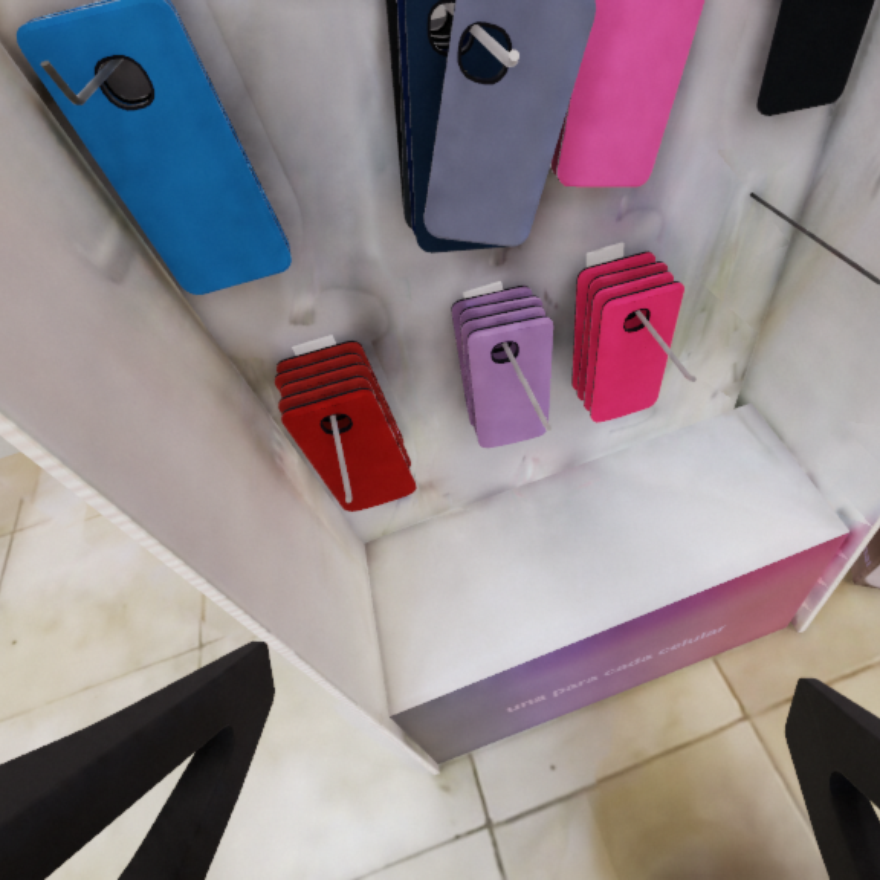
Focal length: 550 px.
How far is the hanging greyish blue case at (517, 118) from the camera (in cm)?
29.3
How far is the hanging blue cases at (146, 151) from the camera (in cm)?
31.8
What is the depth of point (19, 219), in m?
0.254
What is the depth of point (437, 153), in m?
0.292
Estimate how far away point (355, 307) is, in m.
0.464
